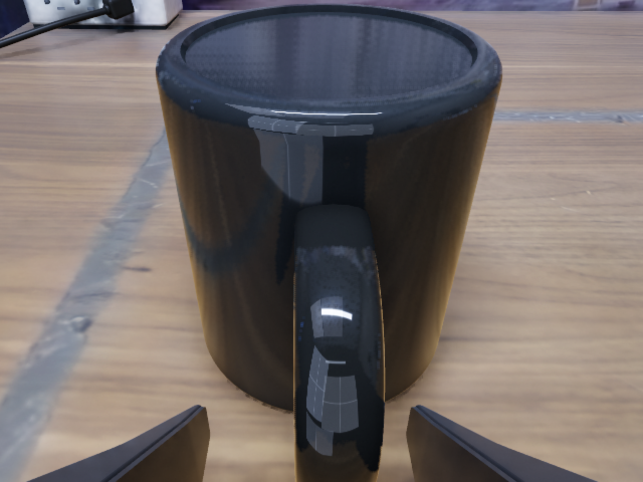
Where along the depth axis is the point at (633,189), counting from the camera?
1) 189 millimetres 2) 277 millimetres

2)

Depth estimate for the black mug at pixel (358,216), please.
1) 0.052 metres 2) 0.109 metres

2)

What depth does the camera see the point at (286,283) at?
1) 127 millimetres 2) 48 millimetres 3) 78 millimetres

1)

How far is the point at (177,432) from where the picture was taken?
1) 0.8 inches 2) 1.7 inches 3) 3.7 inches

3)

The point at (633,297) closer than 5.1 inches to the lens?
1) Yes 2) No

2)

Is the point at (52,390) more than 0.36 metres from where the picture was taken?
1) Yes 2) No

2)

